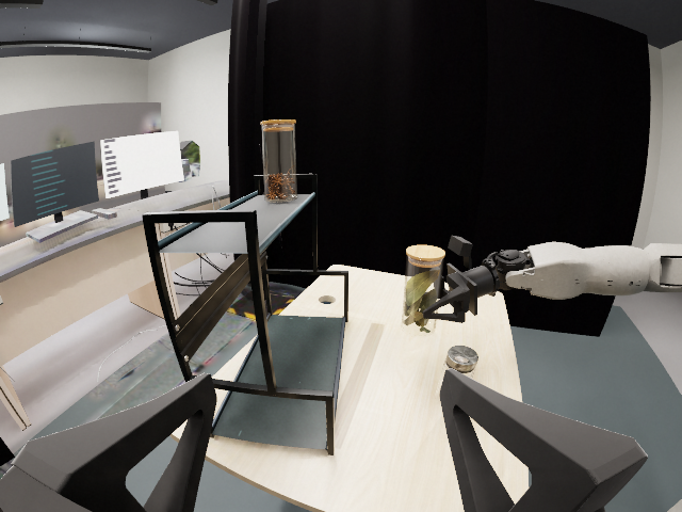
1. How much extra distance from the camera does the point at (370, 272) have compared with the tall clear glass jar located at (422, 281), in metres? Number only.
0.55
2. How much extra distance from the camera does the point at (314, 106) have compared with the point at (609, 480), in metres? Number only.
1.60
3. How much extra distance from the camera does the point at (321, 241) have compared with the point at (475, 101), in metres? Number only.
0.48
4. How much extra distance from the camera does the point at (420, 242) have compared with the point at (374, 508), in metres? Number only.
1.41
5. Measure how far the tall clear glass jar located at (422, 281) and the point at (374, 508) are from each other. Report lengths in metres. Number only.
0.36
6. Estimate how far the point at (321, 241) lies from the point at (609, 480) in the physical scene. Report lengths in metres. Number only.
1.89
